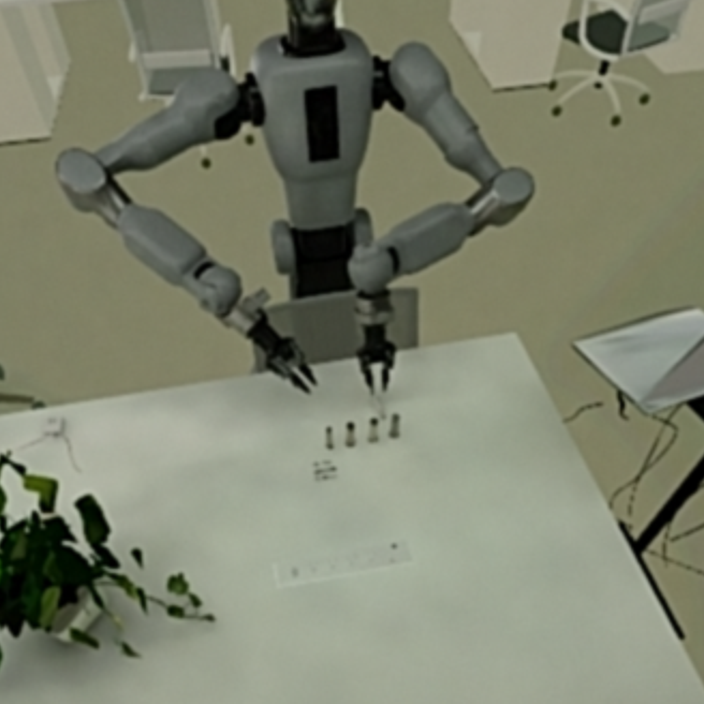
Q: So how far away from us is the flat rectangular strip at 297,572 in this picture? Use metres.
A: The camera is 1.18 m from the flat rectangular strip at 297,572.
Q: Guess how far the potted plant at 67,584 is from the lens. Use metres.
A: 0.97 m or so.
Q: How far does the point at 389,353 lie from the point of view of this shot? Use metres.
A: I'd say 1.43 m.
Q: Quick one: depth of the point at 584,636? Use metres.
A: The point at 584,636 sits about 1.09 m away.
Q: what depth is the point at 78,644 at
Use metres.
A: 1.06 m, roughly.
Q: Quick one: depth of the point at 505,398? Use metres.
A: I'd estimate 1.54 m.
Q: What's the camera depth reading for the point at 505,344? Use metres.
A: Estimated at 1.68 m.
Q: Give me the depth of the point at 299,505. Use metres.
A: I'd estimate 1.30 m.
